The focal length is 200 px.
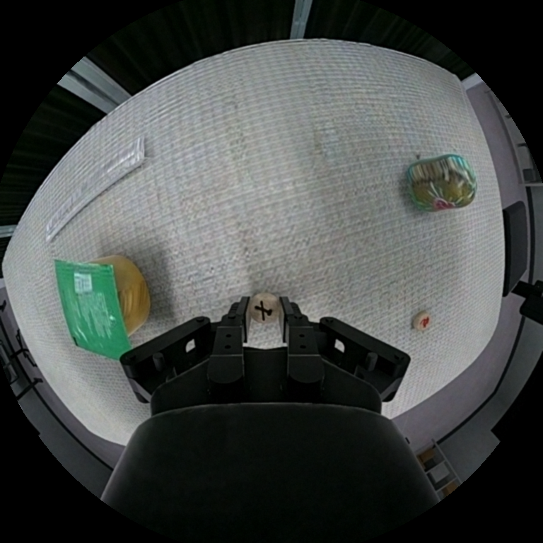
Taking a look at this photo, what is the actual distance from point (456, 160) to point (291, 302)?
196 mm

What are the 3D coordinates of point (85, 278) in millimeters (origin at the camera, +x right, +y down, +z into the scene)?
(-158, 6, 114)

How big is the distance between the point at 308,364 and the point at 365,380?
3.1 cm

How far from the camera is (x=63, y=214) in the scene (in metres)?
0.14

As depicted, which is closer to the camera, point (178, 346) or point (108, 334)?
point (178, 346)

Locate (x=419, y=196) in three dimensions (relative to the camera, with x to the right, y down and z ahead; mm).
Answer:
(149, -76, 148)

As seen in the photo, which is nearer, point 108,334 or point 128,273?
point 108,334

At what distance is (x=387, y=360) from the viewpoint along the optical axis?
6.9 centimetres

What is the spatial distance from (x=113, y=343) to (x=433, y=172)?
0.32 m

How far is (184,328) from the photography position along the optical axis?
96 millimetres

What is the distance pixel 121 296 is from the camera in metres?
0.13

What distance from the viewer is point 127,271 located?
153 mm

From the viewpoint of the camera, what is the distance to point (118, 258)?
15.7cm

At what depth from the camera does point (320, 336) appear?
10.7 cm

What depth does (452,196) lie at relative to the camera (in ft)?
0.36

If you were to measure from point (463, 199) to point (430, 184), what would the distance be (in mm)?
35

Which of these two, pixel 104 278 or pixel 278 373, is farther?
pixel 104 278
